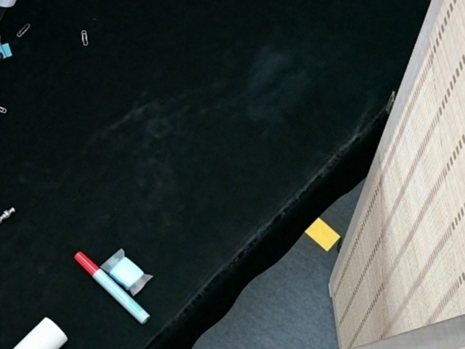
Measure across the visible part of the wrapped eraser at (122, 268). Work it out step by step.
Real span ≈ 6.6 cm
Opposite edges: (110, 257), (143, 286)
Span in pixels = √((143 − 110)² + (286 − 257)²) = 44 px
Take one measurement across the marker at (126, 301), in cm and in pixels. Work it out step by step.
Real span ≈ 10.7 cm
Opposite edges: (95, 271), (146, 320)
Span in pixels = √((146 − 95)² + (320 − 271)²) = 71 px
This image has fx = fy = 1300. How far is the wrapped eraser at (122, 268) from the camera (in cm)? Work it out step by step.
Depth = focal length × real span ÷ span in pixels = 1300 × 6.6 ÷ 44 = 195.0 cm
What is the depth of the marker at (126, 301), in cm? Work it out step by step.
Depth = focal length × real span ÷ span in pixels = 1300 × 10.7 ÷ 71 = 195.9 cm
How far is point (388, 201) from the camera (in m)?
2.059
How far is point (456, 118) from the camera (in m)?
1.632
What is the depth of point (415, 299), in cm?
195.3
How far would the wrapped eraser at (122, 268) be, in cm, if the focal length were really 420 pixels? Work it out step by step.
Depth = focal length × real span ÷ span in pixels = 420 × 6.6 ÷ 44 = 63.0 cm
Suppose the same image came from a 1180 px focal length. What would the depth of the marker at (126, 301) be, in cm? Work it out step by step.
Depth = focal length × real span ÷ span in pixels = 1180 × 10.7 ÷ 71 = 177.8 cm
